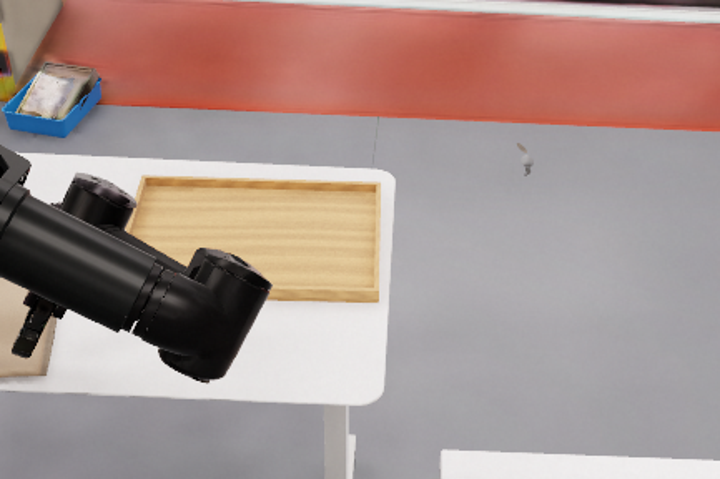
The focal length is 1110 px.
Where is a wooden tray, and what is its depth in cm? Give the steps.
Pixel: (340, 185)
Endpoints: (146, 180), (375, 187)
Apparent size = sqrt((375 - 146)^2 + (187 - 180)^2) = 229 px
Physical size: about 40.1 cm
Distance = focal length * physical size / apparent size = 1110 * 40.1 / 229 = 194.4 cm
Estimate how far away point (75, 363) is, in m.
1.630
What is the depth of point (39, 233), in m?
1.056
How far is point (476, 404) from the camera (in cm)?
270.8
